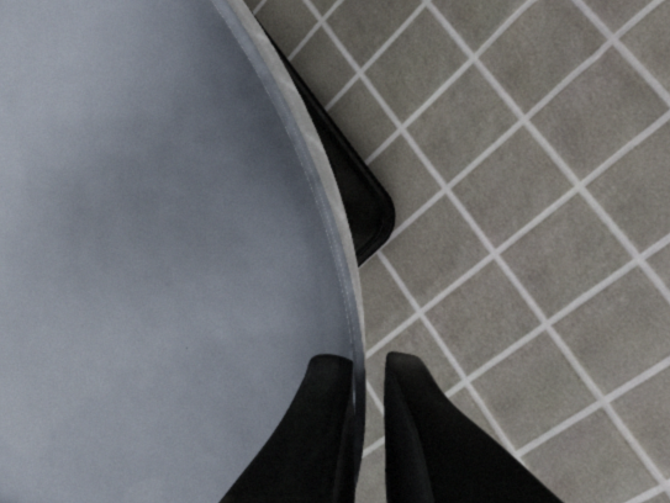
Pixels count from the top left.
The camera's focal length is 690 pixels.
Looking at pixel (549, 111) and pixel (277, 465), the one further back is pixel (549, 111).
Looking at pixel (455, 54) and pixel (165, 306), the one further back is pixel (455, 54).
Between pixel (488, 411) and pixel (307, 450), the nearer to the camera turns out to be pixel (307, 450).
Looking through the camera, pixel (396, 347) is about 34 centimetres away.
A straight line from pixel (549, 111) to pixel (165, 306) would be 22 centimetres long.
